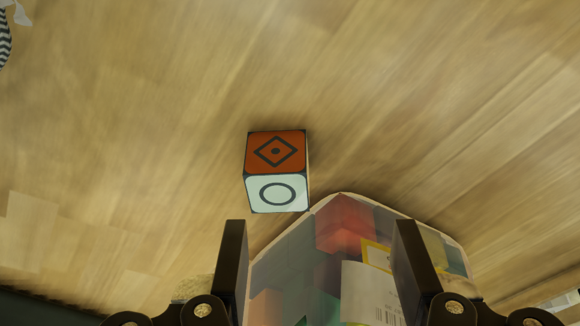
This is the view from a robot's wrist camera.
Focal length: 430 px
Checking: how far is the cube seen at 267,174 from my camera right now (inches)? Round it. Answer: I'd say 8 inches.
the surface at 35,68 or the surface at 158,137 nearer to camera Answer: That's the surface at 35,68.
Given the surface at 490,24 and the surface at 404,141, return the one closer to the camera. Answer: The nearer one is the surface at 490,24.
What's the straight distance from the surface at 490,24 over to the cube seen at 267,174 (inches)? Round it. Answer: Around 4 inches.
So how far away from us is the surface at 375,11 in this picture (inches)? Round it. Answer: I'd say 7 inches.
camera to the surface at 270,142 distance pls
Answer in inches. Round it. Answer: About 8 inches.
